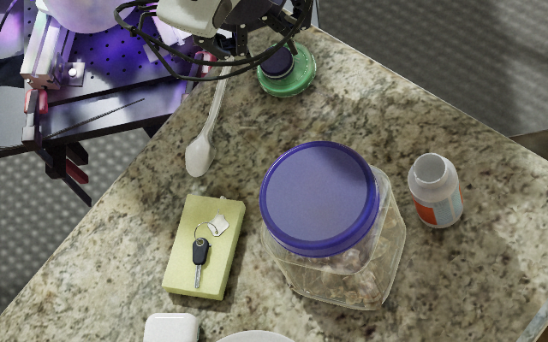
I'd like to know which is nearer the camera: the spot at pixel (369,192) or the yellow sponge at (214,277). The spot at pixel (369,192) is closer to the camera.
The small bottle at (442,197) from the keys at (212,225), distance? approx 0.27 m
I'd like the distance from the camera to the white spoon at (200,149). I'd estimate 1.28 m.
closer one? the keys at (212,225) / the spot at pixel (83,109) I'd say the keys at (212,225).
